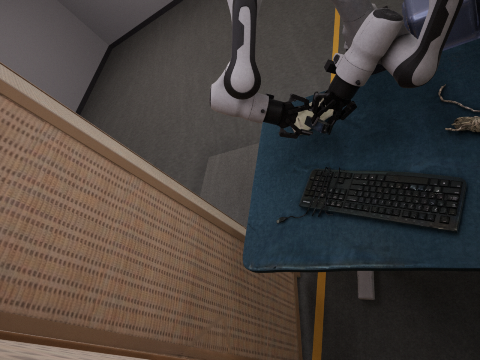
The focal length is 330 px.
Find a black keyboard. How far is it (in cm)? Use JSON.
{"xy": [344, 188], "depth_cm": 103.0}
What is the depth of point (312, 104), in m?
0.966
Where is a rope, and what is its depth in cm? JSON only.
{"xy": [472, 125], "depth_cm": 87.0}
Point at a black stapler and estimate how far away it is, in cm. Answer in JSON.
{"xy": [322, 125], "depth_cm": 97.9}
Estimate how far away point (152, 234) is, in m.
1.009
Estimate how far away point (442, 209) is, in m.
0.831
